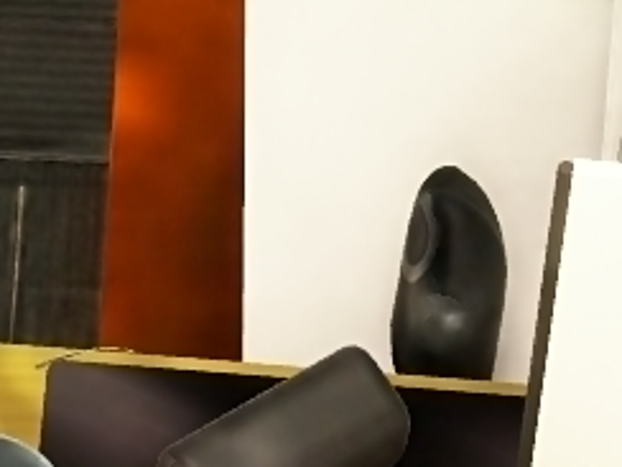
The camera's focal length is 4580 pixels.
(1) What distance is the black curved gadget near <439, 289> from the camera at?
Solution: 2.52 m.
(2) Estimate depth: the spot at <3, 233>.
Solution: That's 3.40 m.
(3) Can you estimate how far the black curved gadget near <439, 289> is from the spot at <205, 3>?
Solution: approx 1.04 m
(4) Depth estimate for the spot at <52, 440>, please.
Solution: It's roughly 2.39 m from the lens.
